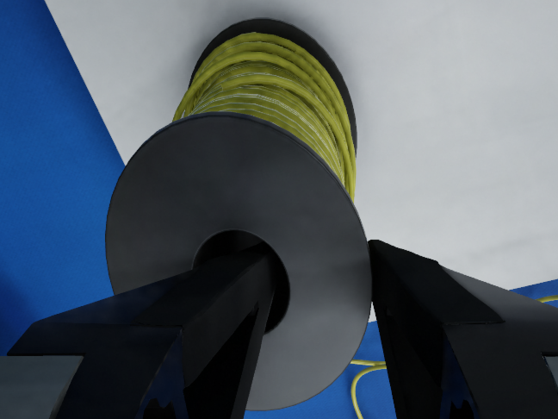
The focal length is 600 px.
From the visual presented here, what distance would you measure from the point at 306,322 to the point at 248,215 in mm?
35

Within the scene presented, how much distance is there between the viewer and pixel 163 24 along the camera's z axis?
23.1 cm

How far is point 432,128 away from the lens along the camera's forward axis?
9.67 inches

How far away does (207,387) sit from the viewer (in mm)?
129

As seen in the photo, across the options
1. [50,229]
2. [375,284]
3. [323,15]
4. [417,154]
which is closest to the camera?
[375,284]

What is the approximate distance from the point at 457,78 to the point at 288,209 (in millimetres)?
129

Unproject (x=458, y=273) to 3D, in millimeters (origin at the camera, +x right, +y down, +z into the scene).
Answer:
(38, 13, 123)

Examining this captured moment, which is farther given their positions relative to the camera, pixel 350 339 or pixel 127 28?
pixel 127 28

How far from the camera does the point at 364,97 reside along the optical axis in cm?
24.1

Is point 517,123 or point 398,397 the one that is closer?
point 398,397

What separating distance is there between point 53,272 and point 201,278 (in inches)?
8.28

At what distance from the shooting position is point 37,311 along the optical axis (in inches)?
12.60

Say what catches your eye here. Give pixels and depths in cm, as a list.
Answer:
- yellow wire (375, 365): 31.1 cm

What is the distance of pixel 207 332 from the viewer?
0.10 metres

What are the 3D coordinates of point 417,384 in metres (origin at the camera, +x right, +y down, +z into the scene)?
(0.029, 0.037, 0.125)

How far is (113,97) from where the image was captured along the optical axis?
0.805 feet

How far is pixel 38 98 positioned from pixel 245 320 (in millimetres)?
171

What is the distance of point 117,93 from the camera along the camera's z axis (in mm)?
244
